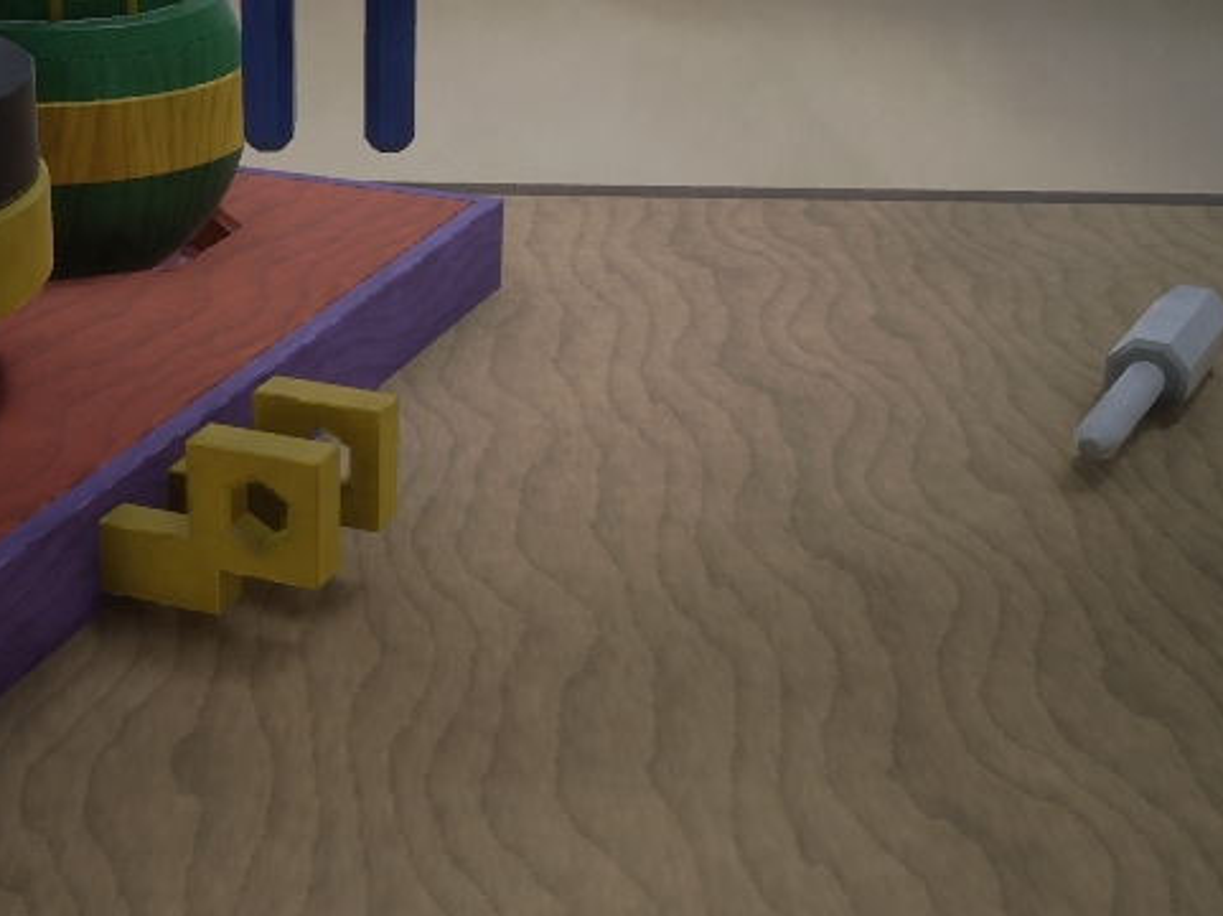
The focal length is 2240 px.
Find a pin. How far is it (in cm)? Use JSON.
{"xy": [1165, 362], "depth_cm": 33.1}
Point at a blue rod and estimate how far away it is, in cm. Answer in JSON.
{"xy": [258, 95], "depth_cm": 14.9}
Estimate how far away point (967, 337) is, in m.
0.369
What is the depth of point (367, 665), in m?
0.263
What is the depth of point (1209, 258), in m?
0.409
